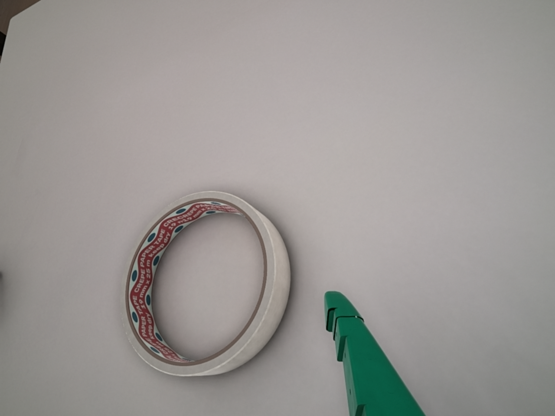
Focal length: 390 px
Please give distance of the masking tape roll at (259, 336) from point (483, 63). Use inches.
approx. 6.6in

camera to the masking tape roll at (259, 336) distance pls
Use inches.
approx. 6.9in

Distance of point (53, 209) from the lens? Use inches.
approx. 11.2in

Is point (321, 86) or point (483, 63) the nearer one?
point (483, 63)

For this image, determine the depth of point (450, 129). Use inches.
approx. 7.3in

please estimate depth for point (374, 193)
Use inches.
approx. 7.5in

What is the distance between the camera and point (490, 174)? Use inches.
approx. 6.8in

